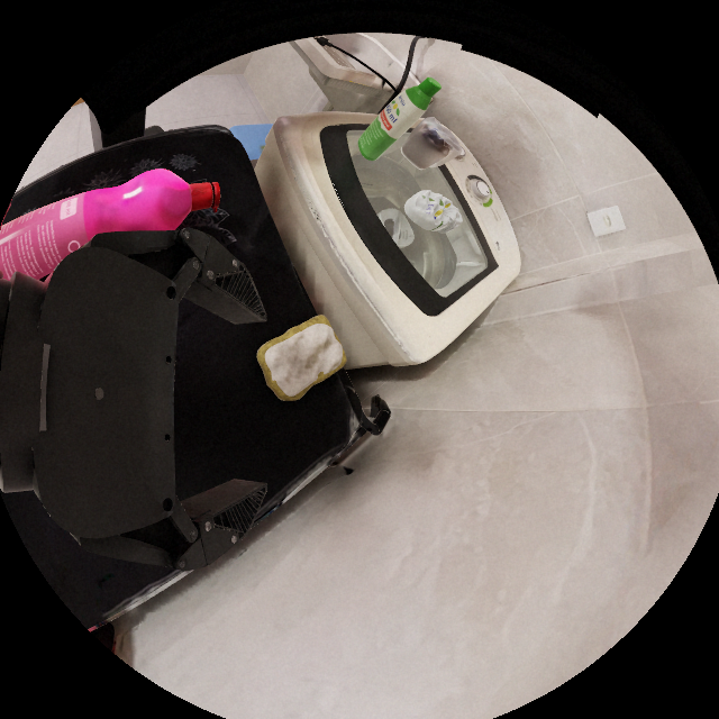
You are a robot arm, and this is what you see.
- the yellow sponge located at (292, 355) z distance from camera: 25.3 cm.
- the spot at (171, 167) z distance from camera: 19.6 cm.
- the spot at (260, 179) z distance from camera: 47.3 cm.
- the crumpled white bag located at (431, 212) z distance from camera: 43.6 cm.
